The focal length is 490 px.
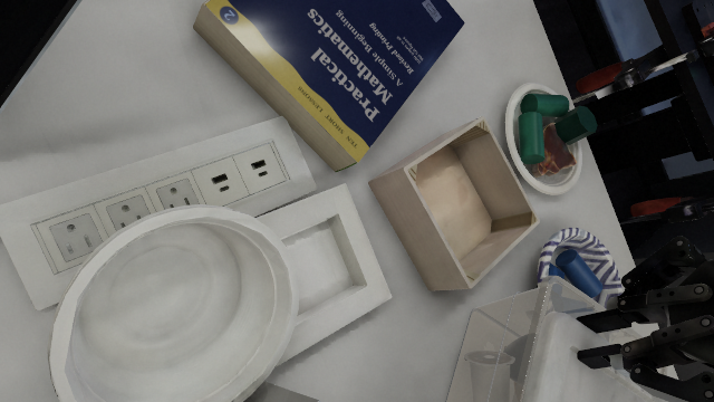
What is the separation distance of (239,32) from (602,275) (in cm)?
52.7

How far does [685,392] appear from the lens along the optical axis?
317 mm

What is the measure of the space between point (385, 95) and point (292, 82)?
9.8 cm

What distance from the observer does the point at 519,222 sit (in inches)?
21.03

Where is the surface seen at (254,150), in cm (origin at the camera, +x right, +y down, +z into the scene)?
(-9.1, -4.5, 43.4)

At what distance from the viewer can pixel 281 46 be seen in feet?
1.391

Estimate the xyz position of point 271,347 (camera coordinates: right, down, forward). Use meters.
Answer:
(-0.062, 0.106, 0.352)

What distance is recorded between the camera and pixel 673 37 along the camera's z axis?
0.606m

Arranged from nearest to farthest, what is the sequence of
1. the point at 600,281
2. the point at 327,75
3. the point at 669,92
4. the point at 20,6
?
1. the point at 20,6
2. the point at 327,75
3. the point at 600,281
4. the point at 669,92

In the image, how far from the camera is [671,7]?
61.7 centimetres

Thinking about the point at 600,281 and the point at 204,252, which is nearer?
the point at 204,252

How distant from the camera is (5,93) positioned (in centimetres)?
29.6

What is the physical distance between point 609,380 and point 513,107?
33.4 cm

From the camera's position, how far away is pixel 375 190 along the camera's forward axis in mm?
491

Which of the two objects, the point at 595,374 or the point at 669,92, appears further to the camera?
the point at 669,92

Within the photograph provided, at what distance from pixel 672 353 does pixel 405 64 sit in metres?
0.339

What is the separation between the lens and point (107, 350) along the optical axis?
1.072ft
